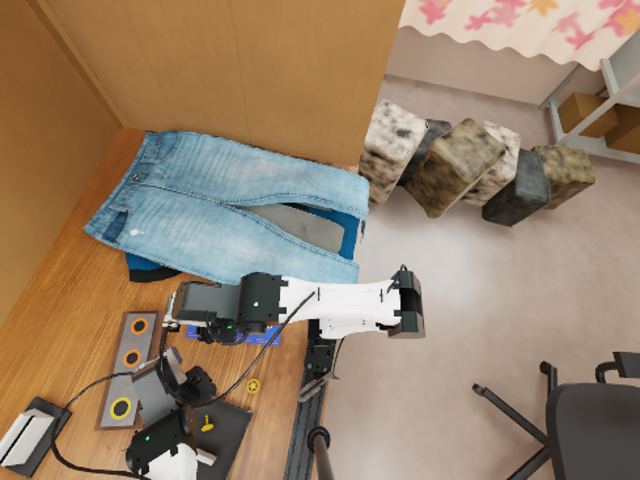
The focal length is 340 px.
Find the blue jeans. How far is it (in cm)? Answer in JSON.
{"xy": [215, 174], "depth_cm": 100.9}
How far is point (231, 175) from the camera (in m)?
1.016
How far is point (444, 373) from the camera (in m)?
1.571
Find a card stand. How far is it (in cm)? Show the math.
Position in the image: (26, 441)
Endpoints: (10, 426), (48, 450)
Span in pixels = sqrt((48 - 10)**2 + (450 - 426)**2) = 45 px
Real span ~ 9.3 cm
Depth = focal length * real span / span in pixels = 340 * 9.3 / 45 = 70.3 cm
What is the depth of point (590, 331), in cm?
174.9
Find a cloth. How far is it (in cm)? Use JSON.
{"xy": [161, 274], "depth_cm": 90.0}
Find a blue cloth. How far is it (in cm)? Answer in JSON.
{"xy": [346, 249], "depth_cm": 99.2}
